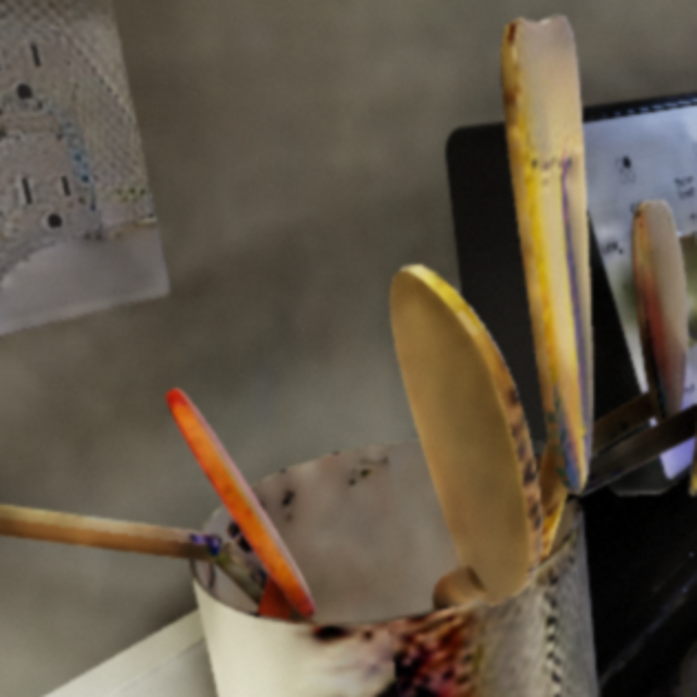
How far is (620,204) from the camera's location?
333mm

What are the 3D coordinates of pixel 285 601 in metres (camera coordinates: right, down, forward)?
(-0.016, 0.069, 0.224)

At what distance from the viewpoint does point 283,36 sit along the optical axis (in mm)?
341

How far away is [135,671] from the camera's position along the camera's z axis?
286mm

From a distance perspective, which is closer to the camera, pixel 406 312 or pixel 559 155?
pixel 406 312

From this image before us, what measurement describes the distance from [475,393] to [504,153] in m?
0.231

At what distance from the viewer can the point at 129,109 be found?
0.293m

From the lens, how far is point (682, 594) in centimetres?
43.0

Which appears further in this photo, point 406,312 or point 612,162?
point 612,162

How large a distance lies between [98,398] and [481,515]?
0.627ft

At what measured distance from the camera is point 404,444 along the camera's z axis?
32.1 centimetres

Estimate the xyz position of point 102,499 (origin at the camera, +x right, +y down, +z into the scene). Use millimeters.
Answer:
(-88, 55, 306)

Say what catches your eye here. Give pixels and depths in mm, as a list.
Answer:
- upright wooden spatula (561, 223): 186 mm
- black spatula (636, 455): 245 mm
- wooden utensil (477, 475): 139 mm
- red utensil (243, 508): 199 mm

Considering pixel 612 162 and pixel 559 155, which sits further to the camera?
pixel 612 162

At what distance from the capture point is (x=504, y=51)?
16.0 cm

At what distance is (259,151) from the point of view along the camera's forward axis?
1.109 feet

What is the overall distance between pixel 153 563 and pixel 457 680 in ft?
0.501

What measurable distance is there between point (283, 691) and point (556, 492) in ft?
0.293
